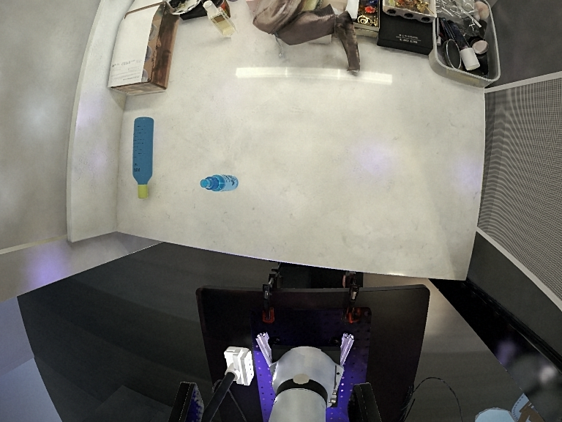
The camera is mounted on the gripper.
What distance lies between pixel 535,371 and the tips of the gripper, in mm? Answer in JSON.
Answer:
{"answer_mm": 390}
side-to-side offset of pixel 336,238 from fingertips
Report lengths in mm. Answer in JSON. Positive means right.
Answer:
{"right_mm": 109}
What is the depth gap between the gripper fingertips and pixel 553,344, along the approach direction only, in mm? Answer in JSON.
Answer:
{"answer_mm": 56}
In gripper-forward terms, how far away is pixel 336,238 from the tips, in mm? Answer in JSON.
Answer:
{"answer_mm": 398}
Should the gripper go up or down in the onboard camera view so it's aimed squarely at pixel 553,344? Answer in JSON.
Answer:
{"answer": "down"}
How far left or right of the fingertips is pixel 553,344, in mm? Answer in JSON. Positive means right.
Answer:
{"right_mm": 351}
